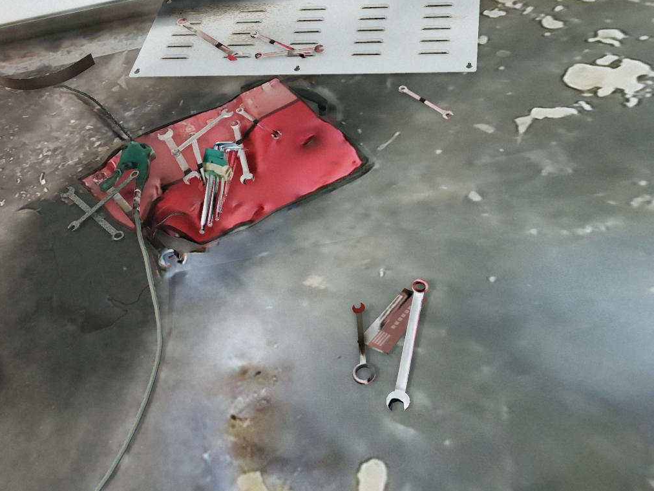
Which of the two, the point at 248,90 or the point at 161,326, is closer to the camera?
the point at 161,326

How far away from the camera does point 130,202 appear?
150.7cm

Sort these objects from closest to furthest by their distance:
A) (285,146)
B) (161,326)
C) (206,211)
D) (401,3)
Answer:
(161,326) → (206,211) → (285,146) → (401,3)

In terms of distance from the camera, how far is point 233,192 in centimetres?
149.2

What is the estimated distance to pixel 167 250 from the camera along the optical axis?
4.627 feet

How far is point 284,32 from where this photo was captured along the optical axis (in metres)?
1.794

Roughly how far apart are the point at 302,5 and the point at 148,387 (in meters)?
0.955

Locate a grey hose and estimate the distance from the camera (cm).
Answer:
(149, 275), 134.9 cm

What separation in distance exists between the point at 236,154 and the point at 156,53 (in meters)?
0.388

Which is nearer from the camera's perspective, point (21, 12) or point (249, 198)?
point (249, 198)

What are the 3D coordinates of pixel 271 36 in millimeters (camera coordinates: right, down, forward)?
(-114, -424, 1791)

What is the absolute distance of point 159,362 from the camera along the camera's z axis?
4.159 feet

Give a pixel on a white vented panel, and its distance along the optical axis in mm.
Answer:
(399, 30), 1748 mm

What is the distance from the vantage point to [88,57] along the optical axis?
179.0cm

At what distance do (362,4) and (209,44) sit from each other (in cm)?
32.6

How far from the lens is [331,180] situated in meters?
1.481

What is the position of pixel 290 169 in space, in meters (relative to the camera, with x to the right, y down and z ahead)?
(-0.063, -0.130, 1.512)

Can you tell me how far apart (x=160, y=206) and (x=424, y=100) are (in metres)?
0.508

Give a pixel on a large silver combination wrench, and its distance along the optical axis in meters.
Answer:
(413, 325), 1.250 meters

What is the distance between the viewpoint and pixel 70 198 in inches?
60.33
